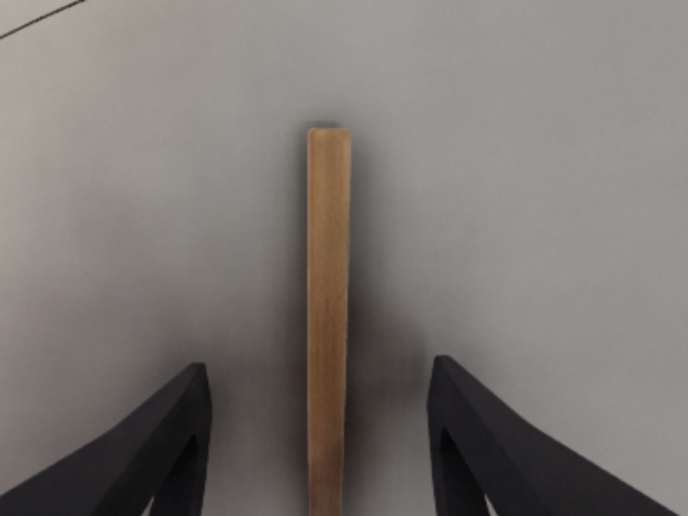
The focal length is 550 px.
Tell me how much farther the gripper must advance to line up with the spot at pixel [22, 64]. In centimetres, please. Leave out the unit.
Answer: 2.4
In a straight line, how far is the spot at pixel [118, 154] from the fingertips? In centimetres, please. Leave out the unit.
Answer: 6.2
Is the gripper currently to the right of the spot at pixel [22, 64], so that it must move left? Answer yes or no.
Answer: Yes.
